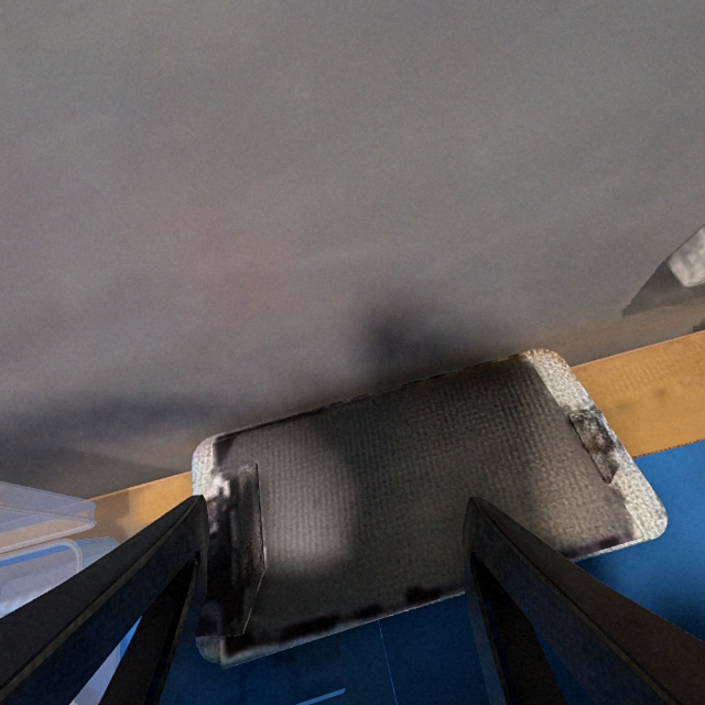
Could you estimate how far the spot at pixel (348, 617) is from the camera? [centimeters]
10.9 cm
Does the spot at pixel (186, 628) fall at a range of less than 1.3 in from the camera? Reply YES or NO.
NO
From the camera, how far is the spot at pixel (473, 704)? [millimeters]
108 mm
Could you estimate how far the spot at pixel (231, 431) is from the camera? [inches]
5.7 in
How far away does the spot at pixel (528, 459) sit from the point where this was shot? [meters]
0.126 m
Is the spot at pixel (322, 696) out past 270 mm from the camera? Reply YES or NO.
NO
